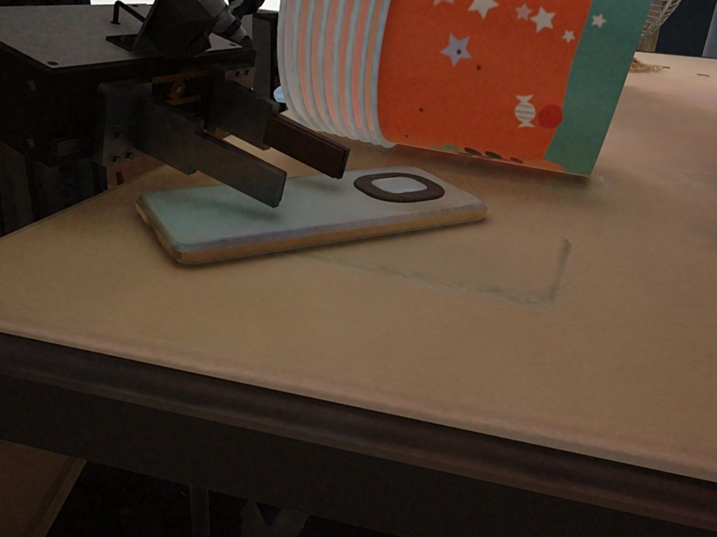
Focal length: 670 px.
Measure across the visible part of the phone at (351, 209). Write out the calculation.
Real span ≈ 16.0 cm
Endpoints: (151, 229), (477, 197)
Apparent span = √((477 - 151)² + (229 - 197)²) = 328 px
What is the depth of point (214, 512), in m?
0.876
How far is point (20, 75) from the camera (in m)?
0.287
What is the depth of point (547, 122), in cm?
37.4
